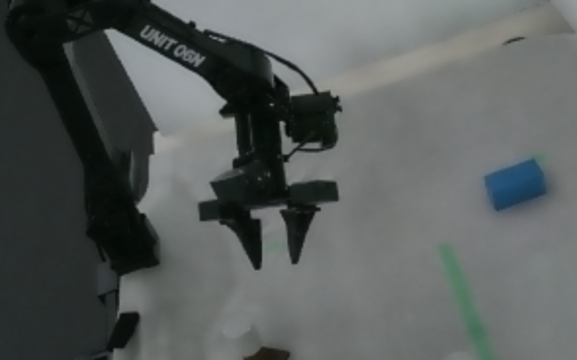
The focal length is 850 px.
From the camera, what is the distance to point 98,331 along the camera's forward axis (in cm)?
241.7

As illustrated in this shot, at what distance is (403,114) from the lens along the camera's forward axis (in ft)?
4.839

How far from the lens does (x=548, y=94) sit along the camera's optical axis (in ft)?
4.575

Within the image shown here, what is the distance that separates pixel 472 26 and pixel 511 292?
0.673 metres

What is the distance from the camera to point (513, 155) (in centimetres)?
131.1

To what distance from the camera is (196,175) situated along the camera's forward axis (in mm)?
1526

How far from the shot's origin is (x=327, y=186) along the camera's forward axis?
1085mm

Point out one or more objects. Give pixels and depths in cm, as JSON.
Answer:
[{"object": "blue block", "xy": [517, 188], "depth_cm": 121.1}]

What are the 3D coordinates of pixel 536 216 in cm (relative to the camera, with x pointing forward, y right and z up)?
(120.1, 35.8, -5.1)

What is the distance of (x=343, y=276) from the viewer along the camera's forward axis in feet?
4.048

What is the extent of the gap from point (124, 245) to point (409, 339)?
16.37 inches

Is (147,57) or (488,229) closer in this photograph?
(488,229)

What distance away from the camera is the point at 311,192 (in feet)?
3.490

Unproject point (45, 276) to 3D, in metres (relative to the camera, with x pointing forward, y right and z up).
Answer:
(2.665, -0.714, -0.292)

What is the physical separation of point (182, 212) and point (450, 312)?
1.623 ft

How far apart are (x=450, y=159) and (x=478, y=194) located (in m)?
0.100

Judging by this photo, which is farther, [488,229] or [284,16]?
[284,16]
